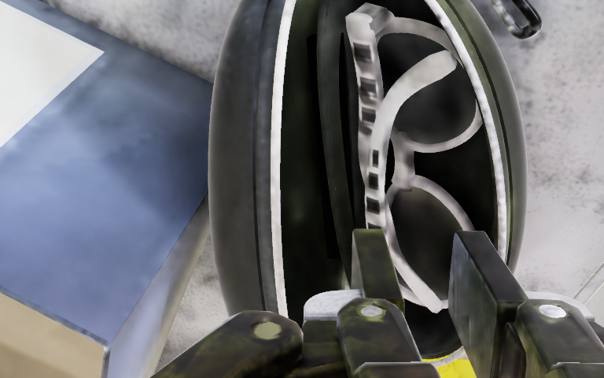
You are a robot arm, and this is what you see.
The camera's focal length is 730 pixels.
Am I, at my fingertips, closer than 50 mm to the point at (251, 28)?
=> No
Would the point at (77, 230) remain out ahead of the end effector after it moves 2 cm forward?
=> Yes
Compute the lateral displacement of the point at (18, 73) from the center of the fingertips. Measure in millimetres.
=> Left by 119 mm
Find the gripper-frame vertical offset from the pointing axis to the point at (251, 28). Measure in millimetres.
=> Up by 51 mm
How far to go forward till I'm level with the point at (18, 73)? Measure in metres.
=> Around 0.086 m
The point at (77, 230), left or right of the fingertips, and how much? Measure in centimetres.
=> Left by 9.0 cm
